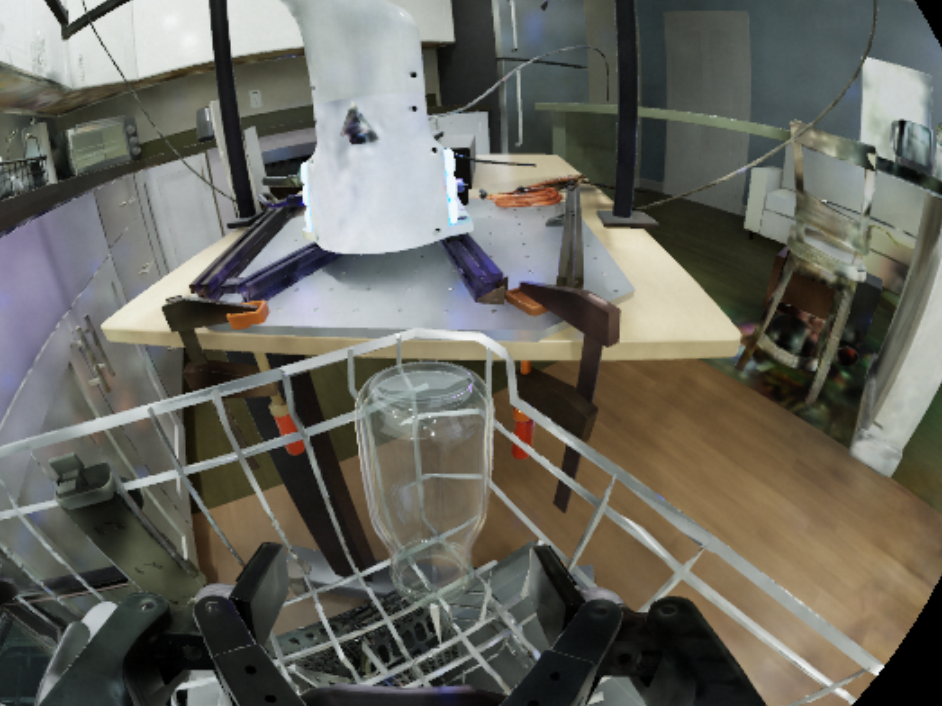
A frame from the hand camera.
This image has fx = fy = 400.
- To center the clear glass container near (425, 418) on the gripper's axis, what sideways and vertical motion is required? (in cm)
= 0.7 right and 4.4 up
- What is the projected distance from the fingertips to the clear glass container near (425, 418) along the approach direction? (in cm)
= 4.8
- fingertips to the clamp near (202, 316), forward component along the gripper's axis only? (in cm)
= 19.9
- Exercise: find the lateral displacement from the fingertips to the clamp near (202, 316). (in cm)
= 19.4 left
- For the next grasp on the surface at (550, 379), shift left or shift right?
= right
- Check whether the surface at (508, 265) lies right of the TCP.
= Yes
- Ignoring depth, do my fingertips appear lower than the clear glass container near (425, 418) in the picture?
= Yes
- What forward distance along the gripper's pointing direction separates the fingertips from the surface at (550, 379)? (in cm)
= 20.2
